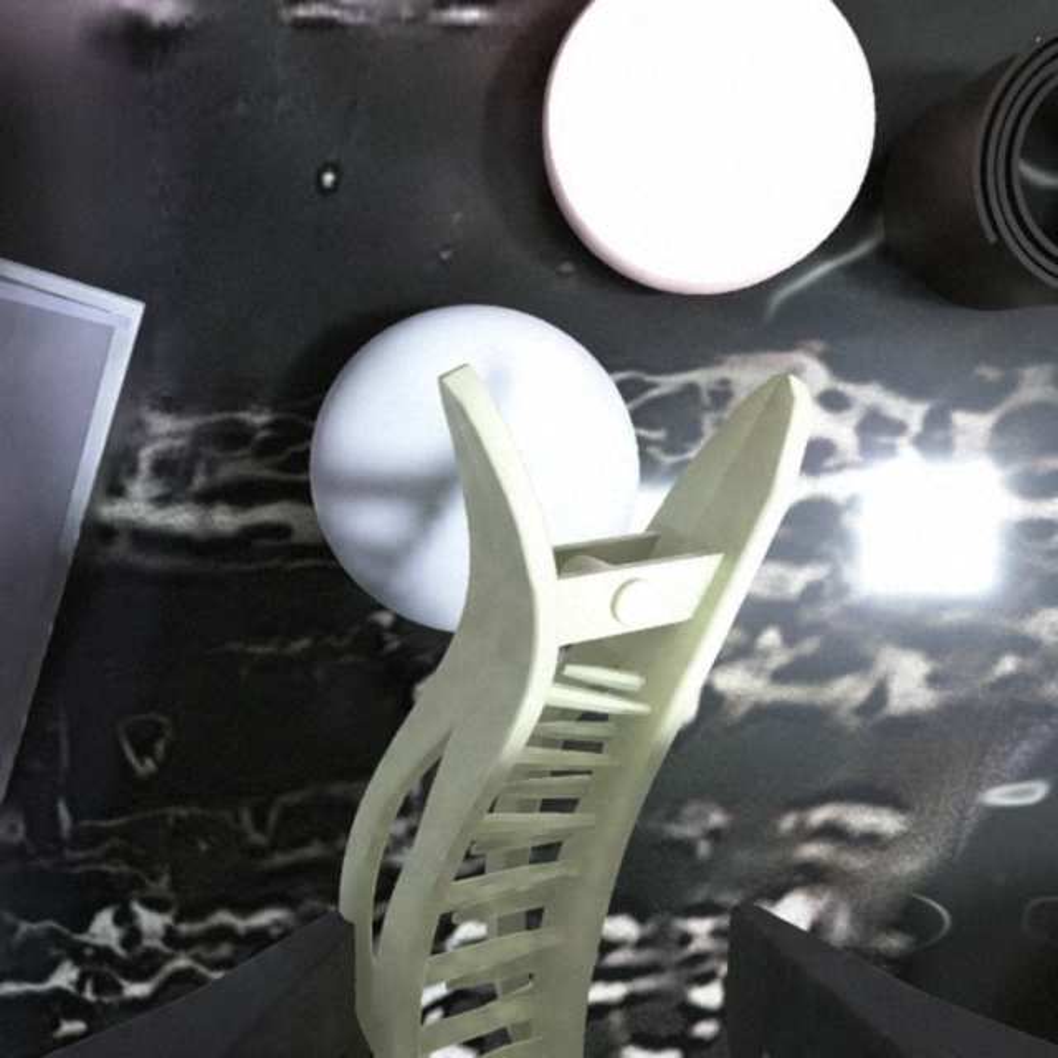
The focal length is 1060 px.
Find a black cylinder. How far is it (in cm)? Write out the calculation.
Location: (1010, 263)
Opposite edges: (969, 79), (969, 309)
Apparent span = 309 - 79 = 230 px
True span ≈ 3.7 cm
Depth = focal length * true span / apparent span = 1060 * 3.7 / 230 = 17.1 cm
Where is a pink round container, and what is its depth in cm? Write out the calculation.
Location: (665, 141)
Opposite edges: (544, 147), (872, 147)
Apparent span = 872 - 544 = 328 px
True span ≈ 5.0 cm
Depth = focal length * true span / apparent span = 1060 * 5.0 / 328 = 16.2 cm
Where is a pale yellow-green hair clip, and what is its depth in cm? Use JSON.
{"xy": [681, 597], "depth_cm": 9.0}
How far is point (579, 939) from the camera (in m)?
0.090
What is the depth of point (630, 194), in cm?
16.3
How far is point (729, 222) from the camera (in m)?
0.164
